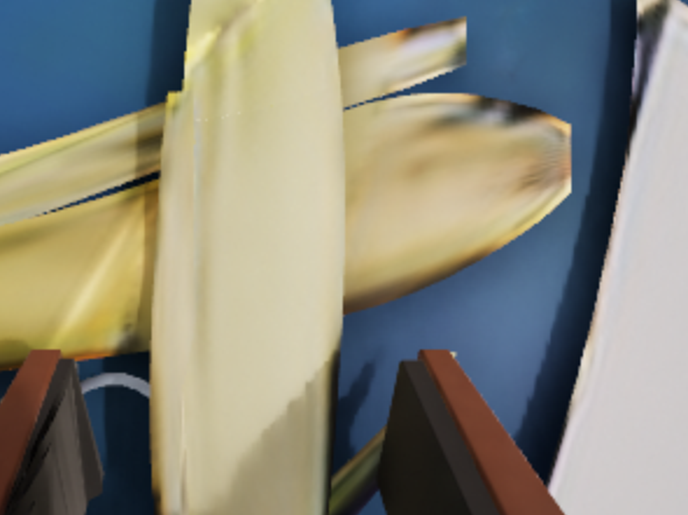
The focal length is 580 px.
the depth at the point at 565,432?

~0.113 meters

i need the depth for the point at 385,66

~0.115 meters

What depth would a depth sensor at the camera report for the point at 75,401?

~0.075 meters

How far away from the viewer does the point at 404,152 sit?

~0.109 meters

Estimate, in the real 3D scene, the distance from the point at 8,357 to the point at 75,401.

~0.026 meters

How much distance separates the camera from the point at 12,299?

~0.088 meters

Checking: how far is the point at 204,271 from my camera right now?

~0.092 meters

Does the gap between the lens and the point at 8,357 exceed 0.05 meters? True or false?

true

